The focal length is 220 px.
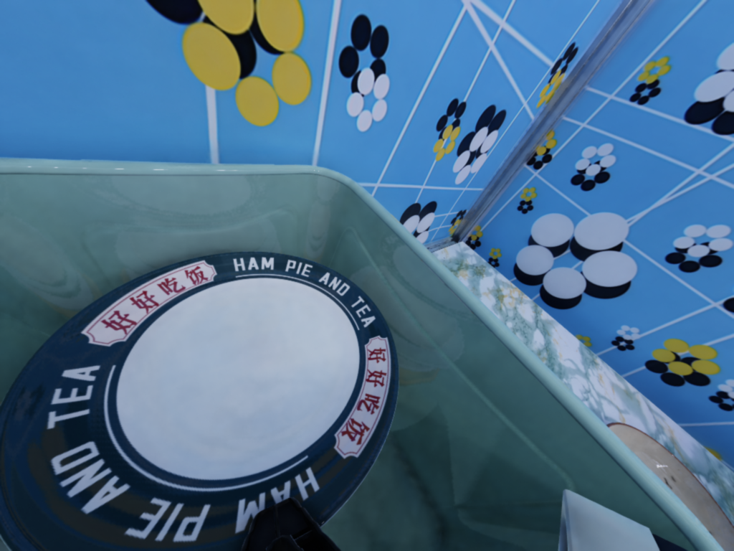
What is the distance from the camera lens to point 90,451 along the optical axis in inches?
3.48

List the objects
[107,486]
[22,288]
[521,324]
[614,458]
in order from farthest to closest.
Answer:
[521,324], [22,288], [614,458], [107,486]

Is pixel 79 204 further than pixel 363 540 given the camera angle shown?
No

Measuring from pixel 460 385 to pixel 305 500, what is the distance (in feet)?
0.413

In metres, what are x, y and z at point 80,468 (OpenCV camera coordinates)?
(-0.108, 0.073, 0.084)

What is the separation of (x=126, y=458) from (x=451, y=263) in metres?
0.543

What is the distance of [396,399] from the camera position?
12.9 cm

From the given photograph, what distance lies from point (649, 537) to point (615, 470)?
0.063 m

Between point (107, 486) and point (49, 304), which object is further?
point (49, 304)

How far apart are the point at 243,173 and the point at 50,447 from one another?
0.569 ft

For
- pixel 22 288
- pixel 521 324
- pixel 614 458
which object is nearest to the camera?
pixel 614 458

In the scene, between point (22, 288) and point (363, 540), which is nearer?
point (22, 288)

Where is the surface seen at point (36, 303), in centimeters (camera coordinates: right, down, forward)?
(-21.1, 1.8, 14.1)

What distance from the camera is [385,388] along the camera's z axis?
0.448 feet

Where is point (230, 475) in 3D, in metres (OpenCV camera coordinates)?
(-0.060, 0.087, 0.096)

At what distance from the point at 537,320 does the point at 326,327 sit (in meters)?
0.518

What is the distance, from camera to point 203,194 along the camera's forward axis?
0.169m

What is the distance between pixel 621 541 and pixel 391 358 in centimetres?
10.7

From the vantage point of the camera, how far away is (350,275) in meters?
0.246

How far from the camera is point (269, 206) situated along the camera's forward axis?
0.207m

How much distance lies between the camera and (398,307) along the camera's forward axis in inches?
8.00

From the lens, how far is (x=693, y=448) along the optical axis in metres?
0.385

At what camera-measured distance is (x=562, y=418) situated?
0.126m
